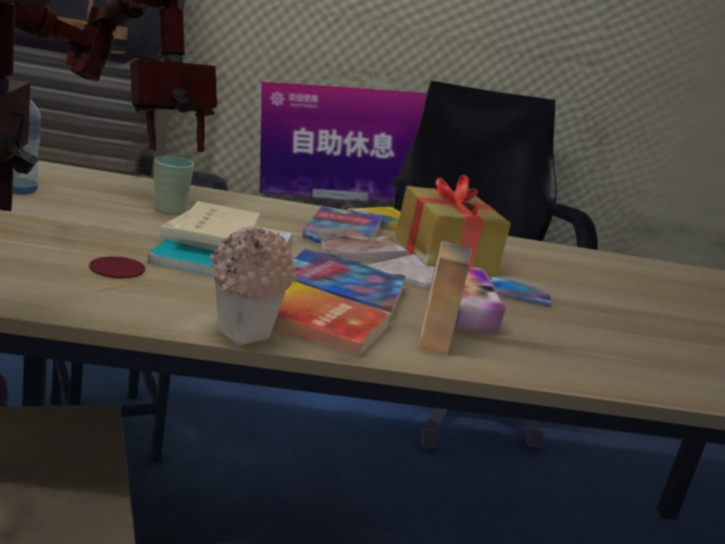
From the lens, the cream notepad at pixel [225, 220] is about 147 cm away.
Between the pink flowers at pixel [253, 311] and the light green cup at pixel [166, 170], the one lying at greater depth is the light green cup.
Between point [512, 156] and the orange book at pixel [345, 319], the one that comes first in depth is the orange book at pixel [345, 319].
